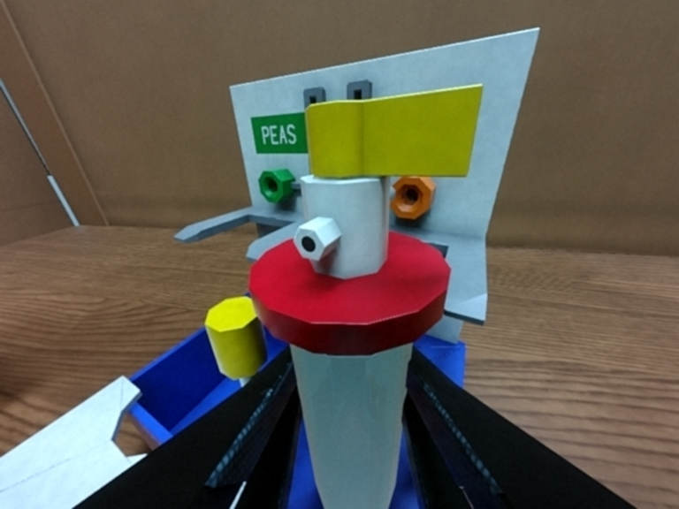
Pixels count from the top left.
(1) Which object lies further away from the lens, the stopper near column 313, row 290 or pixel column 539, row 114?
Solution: Pixel column 539, row 114
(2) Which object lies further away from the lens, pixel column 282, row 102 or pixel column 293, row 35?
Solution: Pixel column 293, row 35
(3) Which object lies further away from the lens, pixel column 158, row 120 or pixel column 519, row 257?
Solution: Pixel column 158, row 120
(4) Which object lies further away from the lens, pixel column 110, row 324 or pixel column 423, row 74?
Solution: Pixel column 110, row 324
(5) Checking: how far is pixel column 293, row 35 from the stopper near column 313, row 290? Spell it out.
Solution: Forty-six centimetres
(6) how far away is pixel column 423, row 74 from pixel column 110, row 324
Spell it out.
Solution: Thirty-eight centimetres
